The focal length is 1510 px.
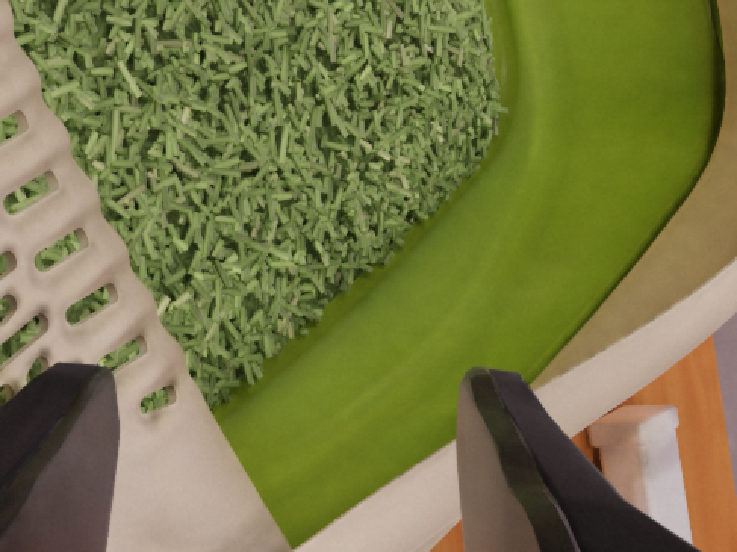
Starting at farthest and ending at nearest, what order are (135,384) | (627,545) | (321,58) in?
1. (321,58)
2. (135,384)
3. (627,545)

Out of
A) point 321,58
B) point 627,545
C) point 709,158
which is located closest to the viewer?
point 627,545

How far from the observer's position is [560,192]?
1.641 feet

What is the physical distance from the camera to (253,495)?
1.058 ft

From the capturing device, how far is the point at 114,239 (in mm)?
296

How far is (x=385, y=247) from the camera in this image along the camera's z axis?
0.480 metres

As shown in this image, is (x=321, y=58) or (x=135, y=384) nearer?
(x=135, y=384)

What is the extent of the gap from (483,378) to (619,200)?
36.0cm

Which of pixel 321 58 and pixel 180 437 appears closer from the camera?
pixel 180 437

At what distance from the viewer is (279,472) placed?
0.383 meters

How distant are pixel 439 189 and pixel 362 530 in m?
0.215

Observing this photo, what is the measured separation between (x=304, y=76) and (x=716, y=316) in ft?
0.484

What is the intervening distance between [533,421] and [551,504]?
24 millimetres

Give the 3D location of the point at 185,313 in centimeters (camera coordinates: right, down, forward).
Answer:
(-4.8, 1.0, 40.1)

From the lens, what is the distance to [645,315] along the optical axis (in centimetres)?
40.8

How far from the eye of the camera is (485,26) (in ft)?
1.731

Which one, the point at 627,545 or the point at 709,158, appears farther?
the point at 709,158

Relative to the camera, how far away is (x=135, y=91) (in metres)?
0.391

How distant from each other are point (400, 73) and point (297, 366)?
10.1 cm

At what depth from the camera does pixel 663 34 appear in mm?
519

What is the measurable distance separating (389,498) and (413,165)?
0.189 m

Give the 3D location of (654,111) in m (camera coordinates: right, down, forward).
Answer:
(0.099, -0.057, 0.523)

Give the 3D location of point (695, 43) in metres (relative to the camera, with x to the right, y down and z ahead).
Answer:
(0.112, -0.080, 0.514)
